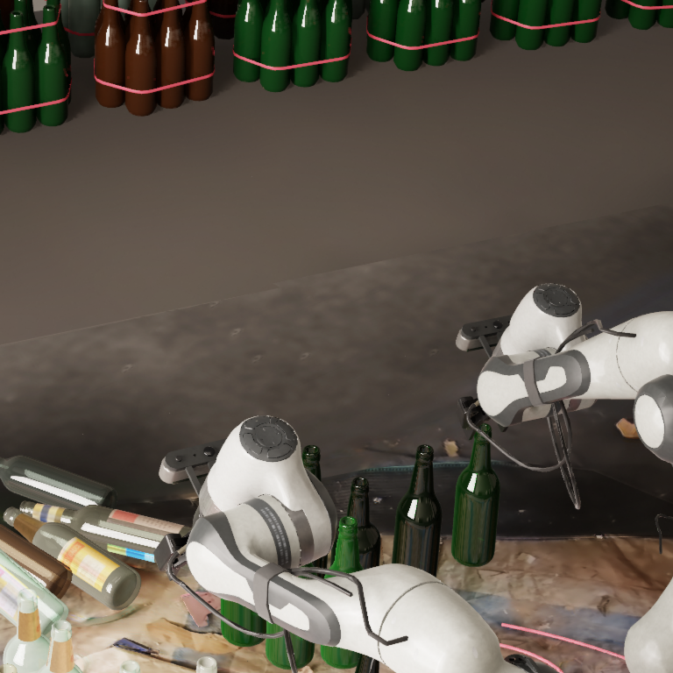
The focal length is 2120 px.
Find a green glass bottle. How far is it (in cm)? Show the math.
Pixel: (474, 492)
Opposite edges: (454, 498), (499, 501)
Apparent span = √((499 − 454)² + (501 − 498)²) = 45 px
True span ≈ 7.1 cm
Distance from the camera = focal length × true span ÷ apparent span = 2120 × 7.1 ÷ 45 = 334.5 cm
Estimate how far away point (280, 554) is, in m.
2.460
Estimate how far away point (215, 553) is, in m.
2.425
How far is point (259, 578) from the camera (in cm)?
238.2
